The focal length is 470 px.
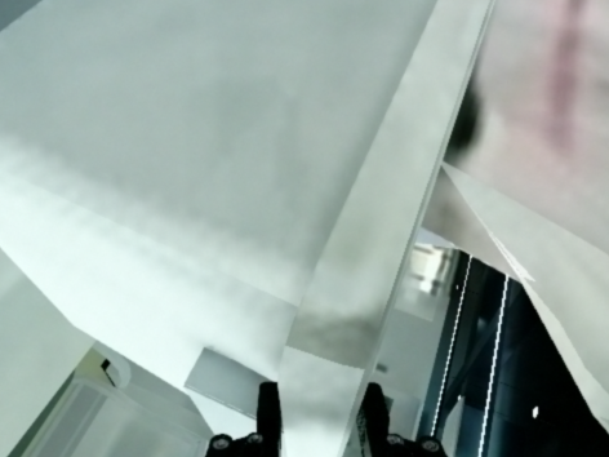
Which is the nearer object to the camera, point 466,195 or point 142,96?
point 466,195

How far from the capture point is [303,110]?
0.19 metres

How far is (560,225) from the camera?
0.509 feet

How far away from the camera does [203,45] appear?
0.22 metres

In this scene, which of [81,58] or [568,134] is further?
[81,58]

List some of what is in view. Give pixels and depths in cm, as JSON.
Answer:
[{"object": "packet", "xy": [595, 235], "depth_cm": 15.2}, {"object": "white storage bin", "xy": [274, 66], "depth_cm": 21.0}]

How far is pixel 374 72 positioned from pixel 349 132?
39 mm

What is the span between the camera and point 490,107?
19.5 cm

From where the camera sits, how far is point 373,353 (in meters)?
0.12

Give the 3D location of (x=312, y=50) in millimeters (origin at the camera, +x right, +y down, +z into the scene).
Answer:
(4, -81, 216)

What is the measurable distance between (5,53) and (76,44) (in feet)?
0.12

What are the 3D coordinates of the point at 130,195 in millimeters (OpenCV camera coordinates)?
(-63, -12, 169)

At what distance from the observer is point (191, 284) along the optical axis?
0.16 m

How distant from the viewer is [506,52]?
22.6 cm

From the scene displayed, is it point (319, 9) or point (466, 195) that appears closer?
point (466, 195)

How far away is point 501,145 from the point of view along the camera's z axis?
17.9cm

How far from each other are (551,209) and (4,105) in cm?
22.3
